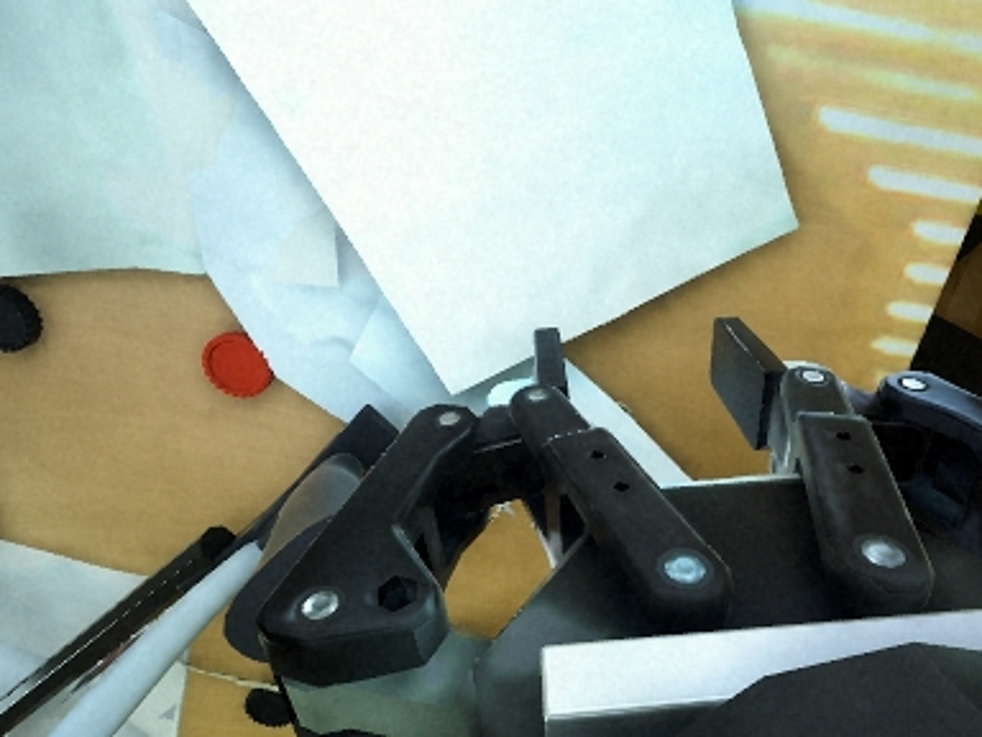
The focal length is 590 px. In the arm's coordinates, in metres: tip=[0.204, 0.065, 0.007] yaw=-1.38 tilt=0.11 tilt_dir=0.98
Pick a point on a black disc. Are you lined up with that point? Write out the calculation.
Black disc: at (11, 318)
Where the gripper would land: (613, 281)
Gap right in the image ≈ -0.274 m
Gap up in the image ≈ -0.008 m
Image right, in the arm's axes = (cos(yaw), sin(yaw)) = (cos(-1.38), sin(-1.38)) = (0.190, -0.982)
Image up, in the arm's axes = (-sin(yaw), cos(yaw)) = (0.982, 0.190)
Move = gap right × image right + gap up × image up = -0.274 × (0.190, -0.982) + (-0.008) × (0.982, 0.190) = (-0.060, 0.268) m
Target = tip + move = (0.204, 0.065) + (-0.060, 0.268) = (0.144, 0.333) m
Distance to move = √((-0.060)² + 0.268²) = 0.275 m
Lined up (within 0.02 m)? 0.275 ≥ 0.02, so no
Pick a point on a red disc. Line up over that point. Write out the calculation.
Red disc: at (223, 354)
Where the gripper would land: (613, 281)
Gap right in the image ≈ -0.180 m
Gap up in the image ≈ -0.029 m
Image right, in the arm's axes = (cos(yaw), sin(yaw)) = (cos(-1.38), sin(-1.38)) = (0.190, -0.982)
Image up, in the arm's axes = (-sin(yaw), cos(yaw)) = (0.982, 0.190)
Move = gap right × image right + gap up × image up = -0.180 × (0.190, -0.982) + (-0.029) × (0.982, 0.190) = (-0.063, 0.171) m
Target = tip + move = (0.204, 0.065) + (-0.063, 0.171) = (0.141, 0.236) m
Distance to move = √((-0.063)² + 0.171²) = 0.182 m
Already lined up (within 0.02 m)? 0.182 ≥ 0.02, so no
